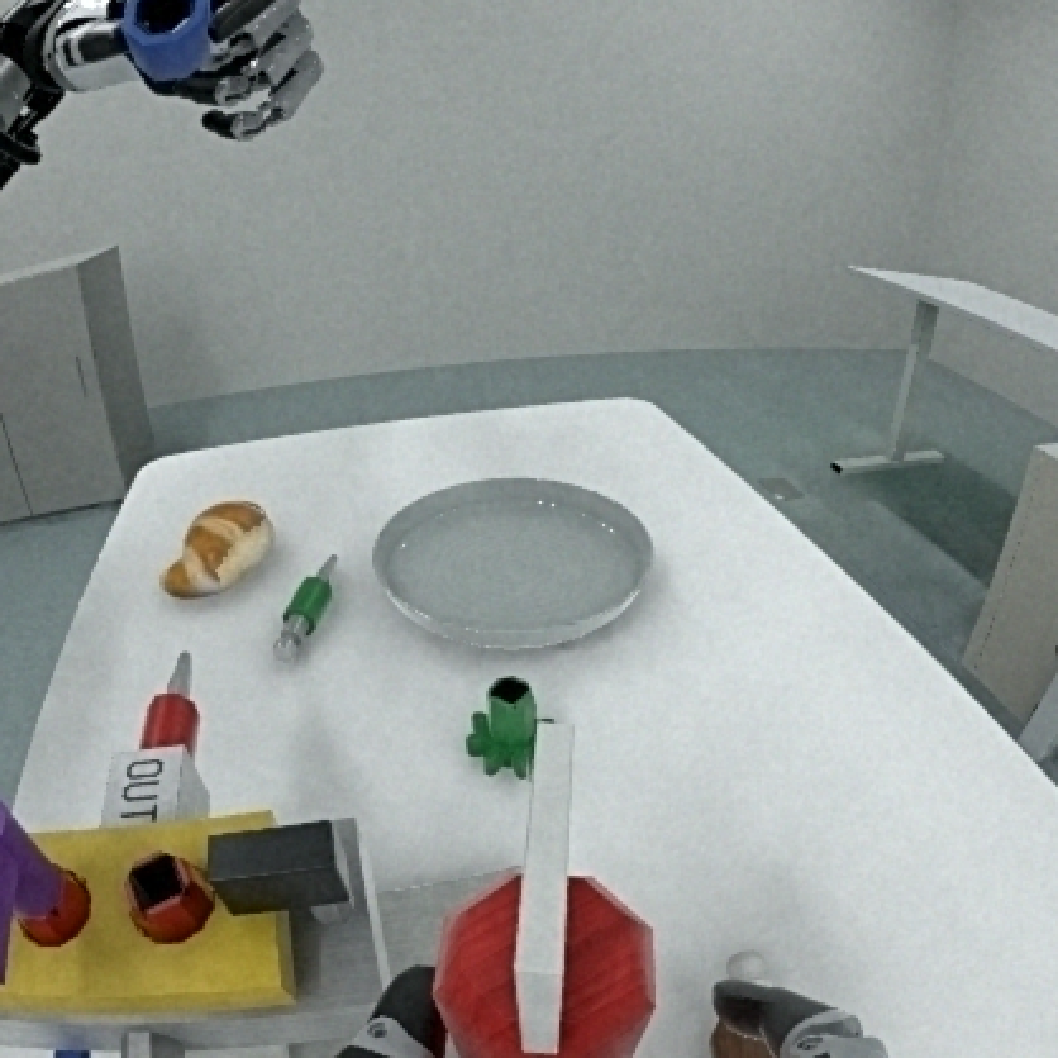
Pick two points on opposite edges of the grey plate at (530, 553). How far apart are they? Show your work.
Actual size: about 18.6 cm
Edge pixels: (372, 563), (652, 563)
Size in pixels = 652 - 372 = 280 px
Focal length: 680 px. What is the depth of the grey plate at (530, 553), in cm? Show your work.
Depth = focal length * actual size / size in pixels = 680 * 18.6 / 280 = 45.2 cm
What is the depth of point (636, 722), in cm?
36.0
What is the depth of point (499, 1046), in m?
0.083
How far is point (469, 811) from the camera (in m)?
0.307
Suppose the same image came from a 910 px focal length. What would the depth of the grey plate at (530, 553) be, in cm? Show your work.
Depth = focal length * actual size / size in pixels = 910 * 18.6 / 280 = 60.5 cm
